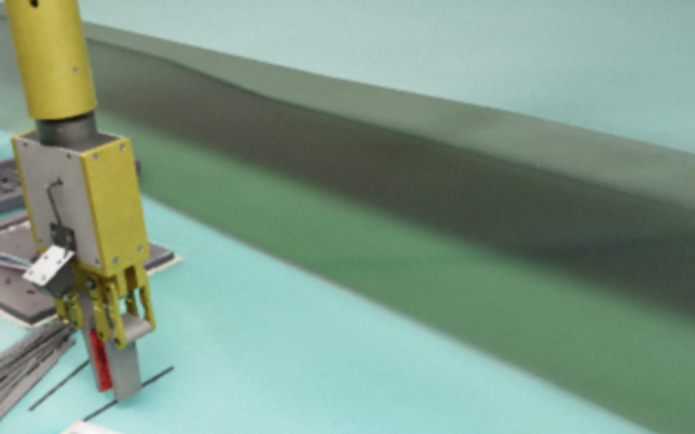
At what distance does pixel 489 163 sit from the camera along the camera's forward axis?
1224 mm

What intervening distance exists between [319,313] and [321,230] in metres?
0.20

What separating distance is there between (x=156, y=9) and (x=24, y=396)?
1760 millimetres

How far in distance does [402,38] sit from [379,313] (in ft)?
3.63

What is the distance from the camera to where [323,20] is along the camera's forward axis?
211.4cm

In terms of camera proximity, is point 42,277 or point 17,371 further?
point 17,371

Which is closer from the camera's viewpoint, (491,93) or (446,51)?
(491,93)

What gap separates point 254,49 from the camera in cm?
190.7

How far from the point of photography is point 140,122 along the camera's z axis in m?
1.52

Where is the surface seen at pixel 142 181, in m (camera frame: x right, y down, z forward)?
(-0.271, -0.047, 1.262)

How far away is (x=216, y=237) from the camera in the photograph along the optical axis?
1.06 metres

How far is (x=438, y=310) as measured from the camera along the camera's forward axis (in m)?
0.88

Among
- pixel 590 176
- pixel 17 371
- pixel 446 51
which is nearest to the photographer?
pixel 17 371

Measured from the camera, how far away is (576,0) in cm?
209.1

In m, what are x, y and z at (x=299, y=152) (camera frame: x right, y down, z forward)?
(-0.066, -0.088, 1.320)

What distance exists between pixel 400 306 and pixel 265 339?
5.23 inches

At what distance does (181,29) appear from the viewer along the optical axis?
2.15 m
